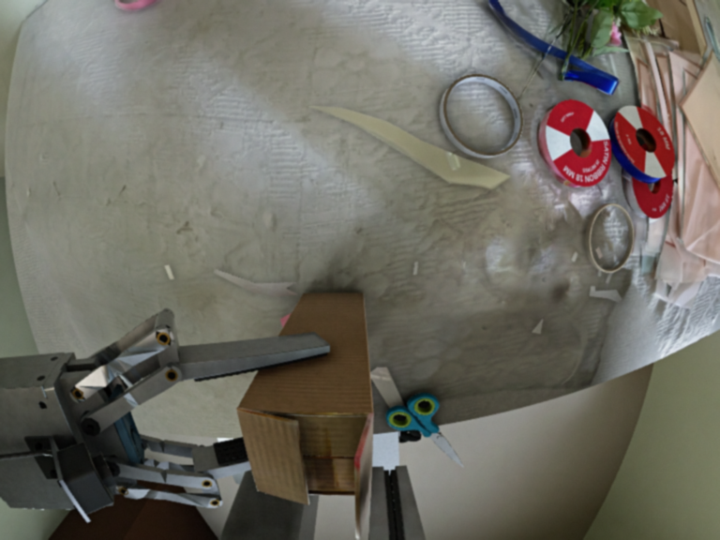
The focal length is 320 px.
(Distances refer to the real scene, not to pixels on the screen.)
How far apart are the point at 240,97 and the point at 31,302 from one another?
44.1cm

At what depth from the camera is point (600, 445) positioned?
1.257 m

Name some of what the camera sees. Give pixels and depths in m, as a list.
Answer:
- blue ribbon spool (639,166): 0.239 m
- loose blue ribbon (588,75): 0.244 m
- thin beige ring (625,215): 0.285 m
- pink ribbon spool (551,127): 0.254 m
- cream strip (444,162): 0.279 m
- brown cardboard box (303,401): 0.129 m

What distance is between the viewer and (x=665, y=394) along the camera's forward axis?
105.2 cm

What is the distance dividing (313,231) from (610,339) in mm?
386

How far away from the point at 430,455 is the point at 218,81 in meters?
1.442

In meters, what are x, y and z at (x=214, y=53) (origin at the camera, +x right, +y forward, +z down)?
(-0.149, 0.255, -0.221)

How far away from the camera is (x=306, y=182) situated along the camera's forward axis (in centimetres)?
28.4

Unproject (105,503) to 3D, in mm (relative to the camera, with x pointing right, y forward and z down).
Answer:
(-111, 82, 102)

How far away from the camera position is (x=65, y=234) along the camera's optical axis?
0.945 ft

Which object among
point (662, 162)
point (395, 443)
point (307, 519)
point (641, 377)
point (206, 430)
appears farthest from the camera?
point (641, 377)

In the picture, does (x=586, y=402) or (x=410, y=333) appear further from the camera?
(x=586, y=402)

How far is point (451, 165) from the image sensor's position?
0.279 metres

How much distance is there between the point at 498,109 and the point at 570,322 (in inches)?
9.68

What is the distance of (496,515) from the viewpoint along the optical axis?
4.365ft

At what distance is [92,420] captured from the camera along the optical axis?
0.337 feet

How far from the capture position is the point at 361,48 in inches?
10.16

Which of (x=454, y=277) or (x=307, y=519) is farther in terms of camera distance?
(x=307, y=519)
